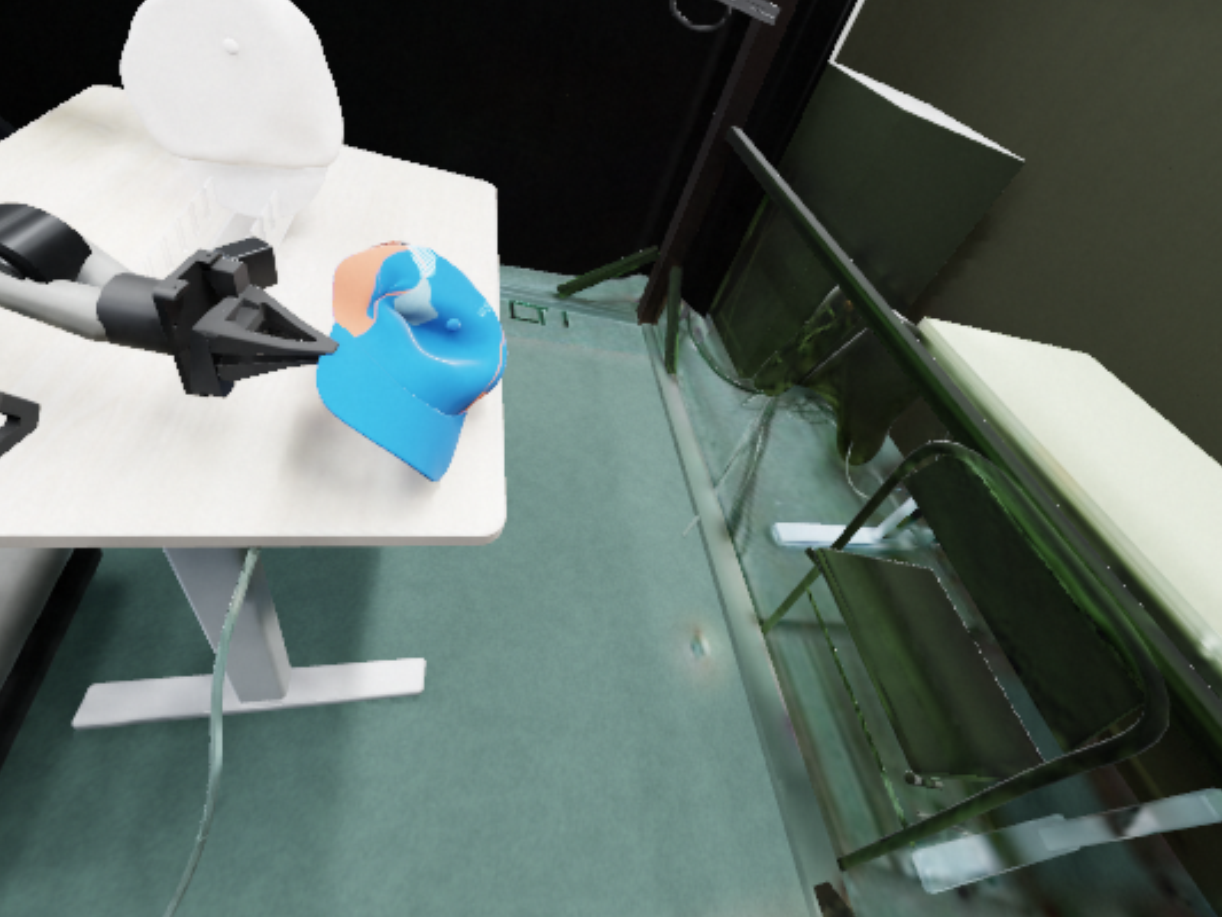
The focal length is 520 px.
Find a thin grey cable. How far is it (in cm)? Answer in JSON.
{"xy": [202, 828], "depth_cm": 44.6}
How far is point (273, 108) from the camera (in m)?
0.602
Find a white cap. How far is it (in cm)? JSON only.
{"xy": [253, 90], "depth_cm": 58.9}
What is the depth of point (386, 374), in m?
0.452
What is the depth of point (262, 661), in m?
0.787
